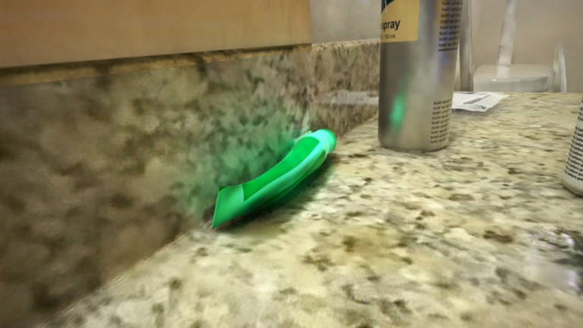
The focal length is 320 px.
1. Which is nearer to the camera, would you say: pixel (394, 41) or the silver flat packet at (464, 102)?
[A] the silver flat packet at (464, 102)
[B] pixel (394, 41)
B
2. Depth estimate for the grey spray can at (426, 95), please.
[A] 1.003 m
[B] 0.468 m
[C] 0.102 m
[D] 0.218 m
D
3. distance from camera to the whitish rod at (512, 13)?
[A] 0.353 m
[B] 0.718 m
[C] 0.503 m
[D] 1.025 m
D
